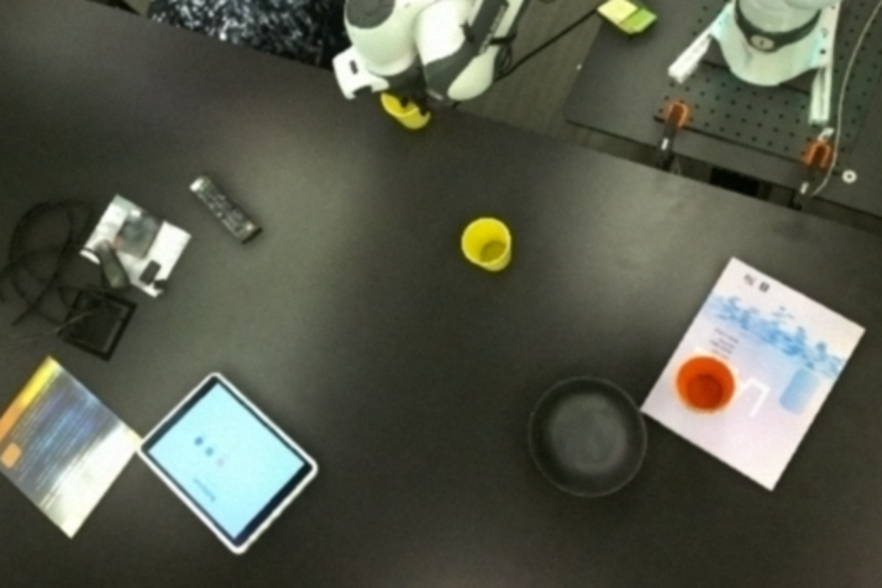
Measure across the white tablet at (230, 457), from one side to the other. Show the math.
Actual size ≈ 18.6 cm
Edge pixels: (185, 503), (268, 420)
Apparent size = √((268 − 185)² + (503 − 420)²) = 117 px
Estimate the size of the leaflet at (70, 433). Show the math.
Actual size ≈ 21.3 cm
Edge pixels: (20, 490), (100, 401)
Apparent size = √((100 − 20)² + (490 − 401)²) = 120 px
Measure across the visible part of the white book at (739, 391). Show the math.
Actual size ≈ 27.8 cm
Edge pixels: (705, 450), (799, 292)
Apparent size = √((799 − 705)² + (450 − 292)²) = 184 px
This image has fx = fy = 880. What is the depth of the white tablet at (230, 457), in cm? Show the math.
Depth = focal length × actual size ÷ apparent size = 880 × 18.6 ÷ 117 = 139.9 cm
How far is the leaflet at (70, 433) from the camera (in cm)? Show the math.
Depth = focal length × actual size ÷ apparent size = 880 × 21.3 ÷ 120 = 156.2 cm
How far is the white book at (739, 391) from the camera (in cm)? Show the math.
Depth = focal length × actual size ÷ apparent size = 880 × 27.8 ÷ 184 = 133.0 cm
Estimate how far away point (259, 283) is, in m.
1.601
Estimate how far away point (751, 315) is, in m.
1.344
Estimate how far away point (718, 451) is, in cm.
130.4
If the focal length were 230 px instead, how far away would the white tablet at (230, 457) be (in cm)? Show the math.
Depth = focal length × actual size ÷ apparent size = 230 × 18.6 ÷ 117 = 36.6 cm
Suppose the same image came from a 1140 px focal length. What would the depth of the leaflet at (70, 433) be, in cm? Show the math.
Depth = focal length × actual size ÷ apparent size = 1140 × 21.3 ÷ 120 = 202.3 cm
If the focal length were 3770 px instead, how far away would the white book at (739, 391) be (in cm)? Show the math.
Depth = focal length × actual size ÷ apparent size = 3770 × 27.8 ÷ 184 = 569.6 cm
